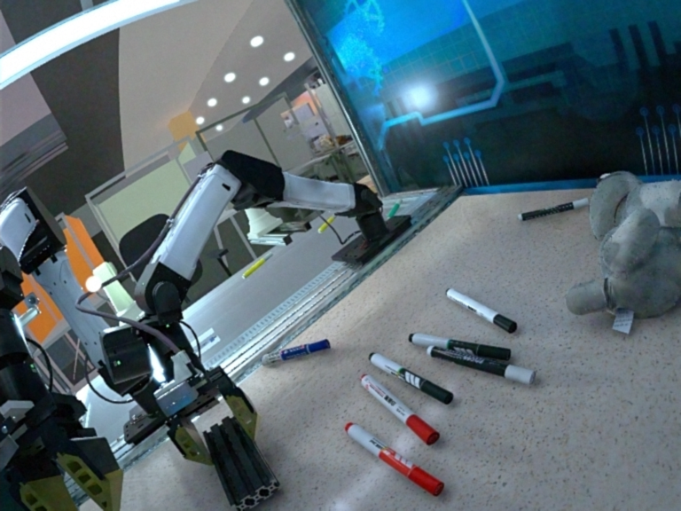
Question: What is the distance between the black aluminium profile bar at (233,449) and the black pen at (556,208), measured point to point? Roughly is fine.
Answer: 65 centimetres

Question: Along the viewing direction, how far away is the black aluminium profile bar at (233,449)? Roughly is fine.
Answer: 38 centimetres

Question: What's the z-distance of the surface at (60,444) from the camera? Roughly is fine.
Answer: 16 centimetres

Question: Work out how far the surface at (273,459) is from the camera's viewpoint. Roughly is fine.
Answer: 37 centimetres

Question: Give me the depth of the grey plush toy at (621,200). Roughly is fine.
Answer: 35 centimetres

